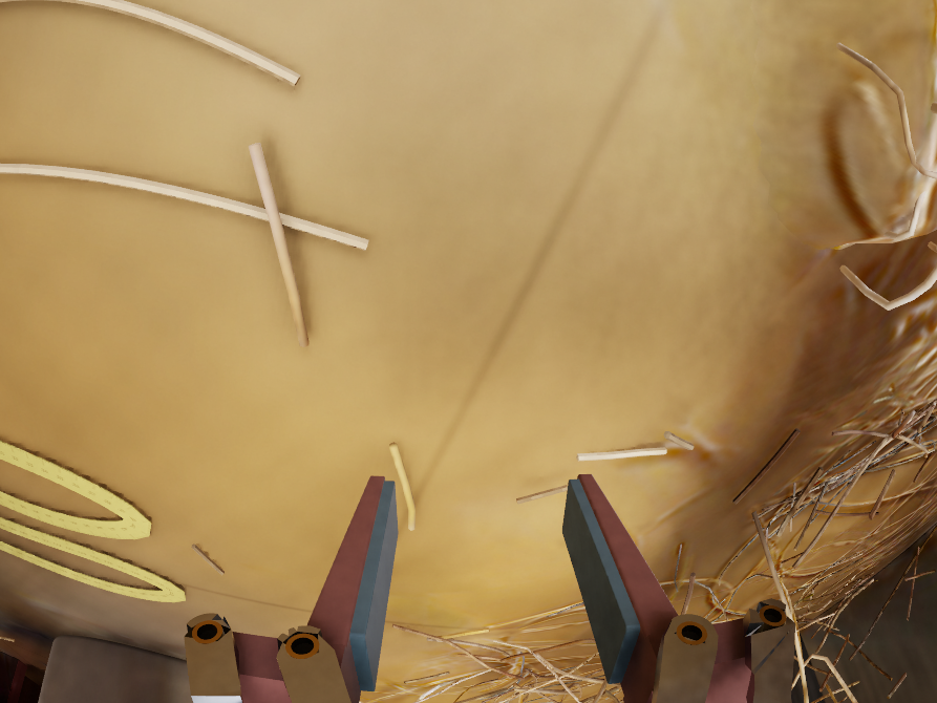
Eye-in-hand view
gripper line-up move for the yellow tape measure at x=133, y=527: Left: 18 centimetres; down: 7 centimetres
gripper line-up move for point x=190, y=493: Left: 13 centimetres; down: 4 centimetres
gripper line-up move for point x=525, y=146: Right: 1 centimetre; up: 10 centimetres
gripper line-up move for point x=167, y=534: Left: 17 centimetres; down: 8 centimetres
